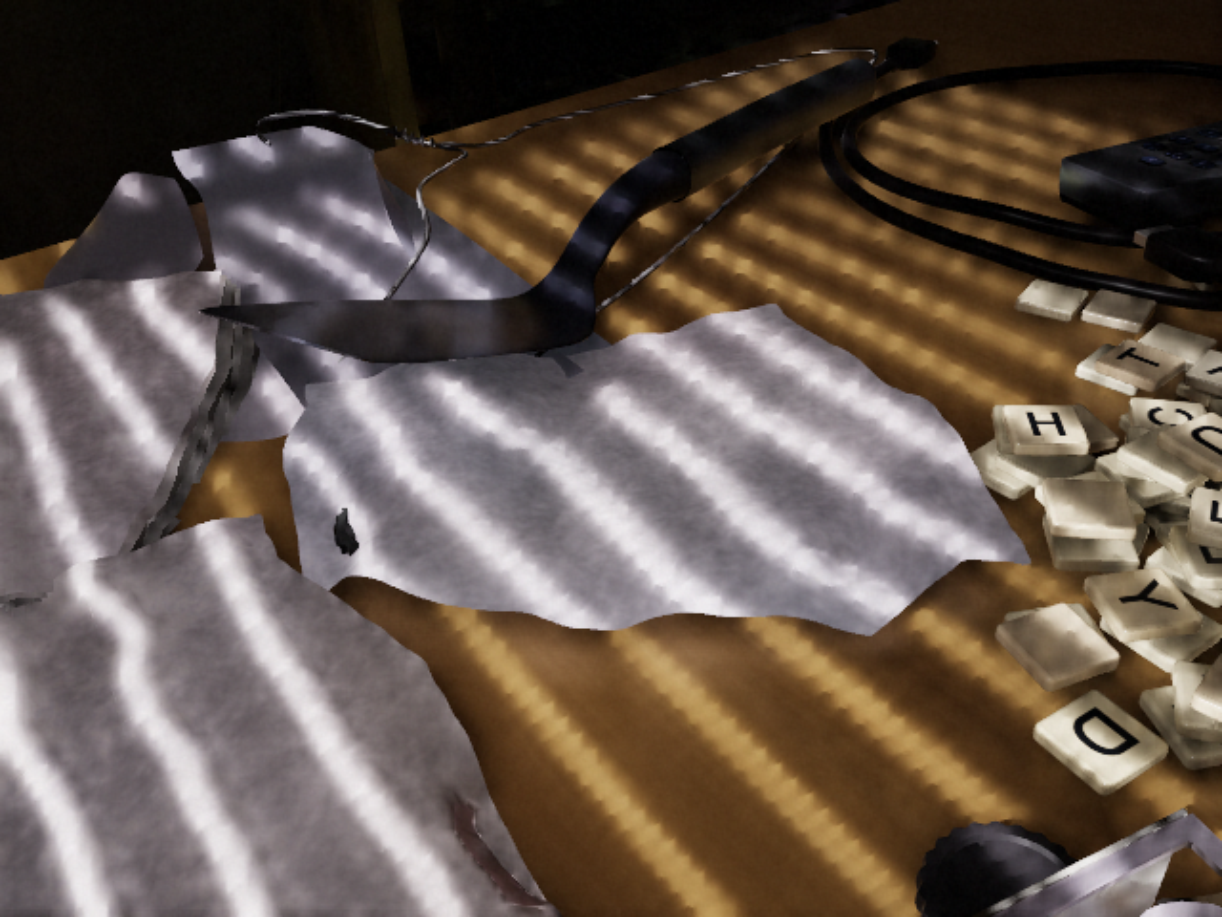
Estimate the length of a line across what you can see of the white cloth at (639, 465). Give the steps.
Physical span ≈ 19.3 cm
Edge pixels: (282, 458), (979, 473)
Apparent span = √((979 - 282)² + (473 - 458)²) = 697 px
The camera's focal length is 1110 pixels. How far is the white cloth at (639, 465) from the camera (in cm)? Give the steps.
Distance from the camera = focal length · physical span / apparent span = 1110 · 19.3 / 697 = 30.7 cm
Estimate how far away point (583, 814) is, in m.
0.221
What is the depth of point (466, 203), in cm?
48.0
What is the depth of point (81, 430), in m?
0.330
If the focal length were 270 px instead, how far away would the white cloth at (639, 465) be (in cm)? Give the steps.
Distance from the camera = focal length · physical span / apparent span = 270 · 19.3 / 697 = 7.5 cm
